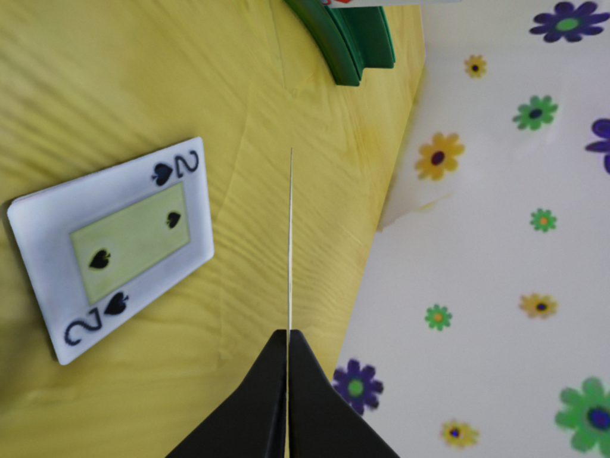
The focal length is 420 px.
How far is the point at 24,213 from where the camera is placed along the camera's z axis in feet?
0.410

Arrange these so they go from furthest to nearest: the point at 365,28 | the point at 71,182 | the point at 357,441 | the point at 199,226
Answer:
1. the point at 365,28
2. the point at 199,226
3. the point at 71,182
4. the point at 357,441

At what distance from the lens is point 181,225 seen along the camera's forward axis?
189 mm

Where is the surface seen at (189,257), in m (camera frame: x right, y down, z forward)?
(-0.055, 0.013, 0.199)

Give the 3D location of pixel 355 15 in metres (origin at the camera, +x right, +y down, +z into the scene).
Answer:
(0.031, -0.130, 0.256)

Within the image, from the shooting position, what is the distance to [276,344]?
0.100m

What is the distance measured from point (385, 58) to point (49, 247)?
244 mm

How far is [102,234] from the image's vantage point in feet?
0.498

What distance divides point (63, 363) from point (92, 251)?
0.041 meters

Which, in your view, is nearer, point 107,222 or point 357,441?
point 357,441

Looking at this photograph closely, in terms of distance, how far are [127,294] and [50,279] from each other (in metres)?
0.035

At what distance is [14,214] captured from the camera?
0.402 feet

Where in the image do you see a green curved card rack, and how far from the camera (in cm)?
[354,31], 27.4 cm

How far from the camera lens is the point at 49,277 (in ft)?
0.449

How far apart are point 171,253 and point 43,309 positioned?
0.192 feet

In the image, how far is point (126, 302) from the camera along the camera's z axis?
0.169 metres

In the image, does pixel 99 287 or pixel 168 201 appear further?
pixel 168 201

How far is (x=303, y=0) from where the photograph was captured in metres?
0.224
